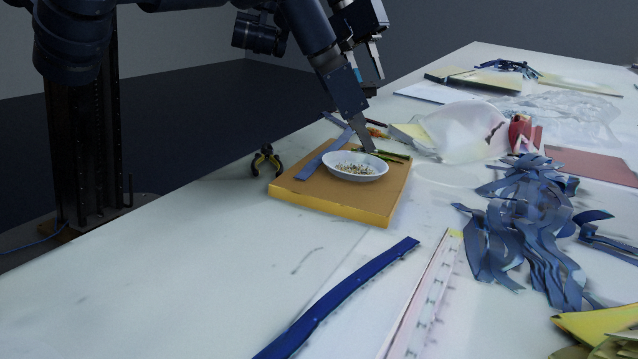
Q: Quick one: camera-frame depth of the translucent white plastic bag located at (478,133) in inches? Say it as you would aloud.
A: forty inches
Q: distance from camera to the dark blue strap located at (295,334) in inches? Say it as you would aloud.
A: eighteen inches
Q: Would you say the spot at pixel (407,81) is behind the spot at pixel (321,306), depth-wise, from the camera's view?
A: yes
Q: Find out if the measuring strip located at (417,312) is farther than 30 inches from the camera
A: no
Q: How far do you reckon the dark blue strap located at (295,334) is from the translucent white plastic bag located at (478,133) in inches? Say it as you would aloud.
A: twenty-nine inches
